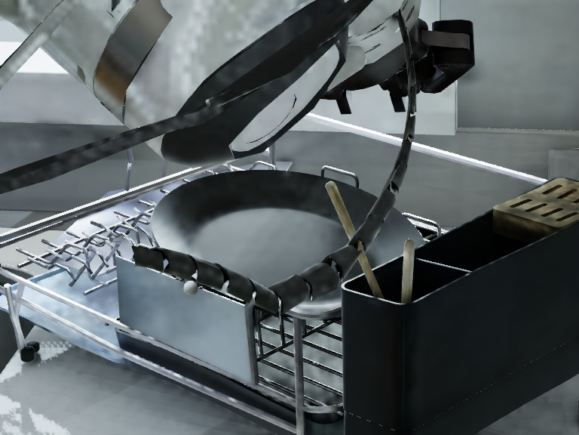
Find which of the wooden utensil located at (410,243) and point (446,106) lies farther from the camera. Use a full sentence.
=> From the camera's viewpoint, the farther of the wooden utensil located at (410,243) and point (446,106) is point (446,106).
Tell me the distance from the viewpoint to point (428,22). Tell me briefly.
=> The z-distance from the camera to point (428,22) is 1.66 m.
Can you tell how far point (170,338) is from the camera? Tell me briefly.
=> The camera sees point (170,338) at a depth of 1.30 m.
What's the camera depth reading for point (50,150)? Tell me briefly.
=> The photo places point (50,150) at a depth of 1.78 m.
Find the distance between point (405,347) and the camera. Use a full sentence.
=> The estimated depth of point (405,347) from the camera is 1.13 m.
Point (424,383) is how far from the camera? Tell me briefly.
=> The camera is separated from point (424,383) by 1.15 m.
